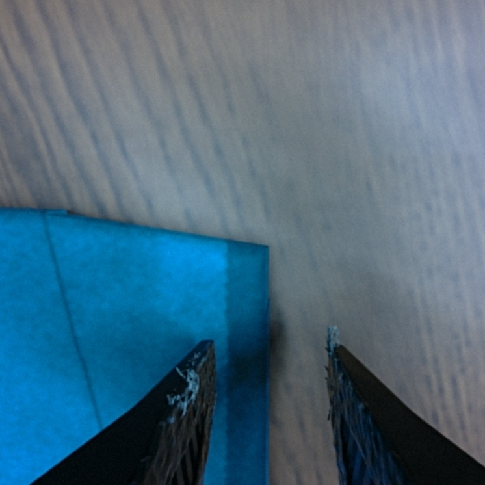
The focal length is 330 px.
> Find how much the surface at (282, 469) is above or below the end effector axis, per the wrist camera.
For the arm to point straight at the surface at (282, 469), its up/down shift in the gripper's own frame is 0.059 m down.
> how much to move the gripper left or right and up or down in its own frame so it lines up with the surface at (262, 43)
To line the gripper up with the surface at (262, 43) in its own frame, it should move 0.004 m left and 0.085 m up.
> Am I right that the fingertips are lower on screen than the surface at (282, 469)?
No.
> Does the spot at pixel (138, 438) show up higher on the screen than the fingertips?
No.
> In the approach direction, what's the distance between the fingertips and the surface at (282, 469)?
The forward distance from the fingertips along the gripper's pointing direction to the surface at (282, 469) is 0.005 m.
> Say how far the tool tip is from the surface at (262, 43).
The gap from the gripper tips to the surface at (262, 43) is around 0.100 m.
